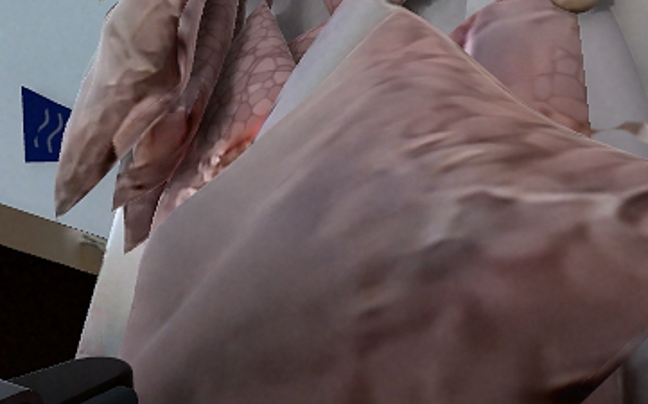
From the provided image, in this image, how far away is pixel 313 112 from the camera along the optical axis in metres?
0.199

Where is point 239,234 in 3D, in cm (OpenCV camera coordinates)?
(-2.1, 0.8, 17.1)

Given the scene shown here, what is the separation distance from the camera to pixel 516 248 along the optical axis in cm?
11.3

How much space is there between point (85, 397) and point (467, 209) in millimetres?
75

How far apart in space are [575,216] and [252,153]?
11.9 cm

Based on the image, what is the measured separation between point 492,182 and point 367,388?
4.3 centimetres

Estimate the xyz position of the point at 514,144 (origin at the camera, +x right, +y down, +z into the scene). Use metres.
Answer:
(0.036, -0.011, 0.135)

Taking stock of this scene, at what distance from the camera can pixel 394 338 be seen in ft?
0.392

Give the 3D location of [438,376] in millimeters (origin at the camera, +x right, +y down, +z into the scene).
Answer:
(19, 29, 115)

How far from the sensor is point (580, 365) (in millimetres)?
108

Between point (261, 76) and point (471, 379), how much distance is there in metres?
0.298

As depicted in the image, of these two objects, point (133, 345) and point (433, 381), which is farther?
point (133, 345)

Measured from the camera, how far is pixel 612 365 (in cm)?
10.8

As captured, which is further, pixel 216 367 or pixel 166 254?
pixel 166 254

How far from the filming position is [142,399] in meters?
0.153

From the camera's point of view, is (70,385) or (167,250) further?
(167,250)

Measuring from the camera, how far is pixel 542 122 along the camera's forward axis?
0.502 ft

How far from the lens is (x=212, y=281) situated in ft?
0.535

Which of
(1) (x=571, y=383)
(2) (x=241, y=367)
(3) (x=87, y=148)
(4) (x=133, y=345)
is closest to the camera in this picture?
(1) (x=571, y=383)

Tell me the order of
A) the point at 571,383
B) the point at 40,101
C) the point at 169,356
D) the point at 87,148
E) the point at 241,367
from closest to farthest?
1. the point at 571,383
2. the point at 241,367
3. the point at 169,356
4. the point at 87,148
5. the point at 40,101

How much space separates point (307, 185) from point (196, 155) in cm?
25.4

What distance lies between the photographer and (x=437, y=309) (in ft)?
0.382

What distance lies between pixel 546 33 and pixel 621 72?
28 mm
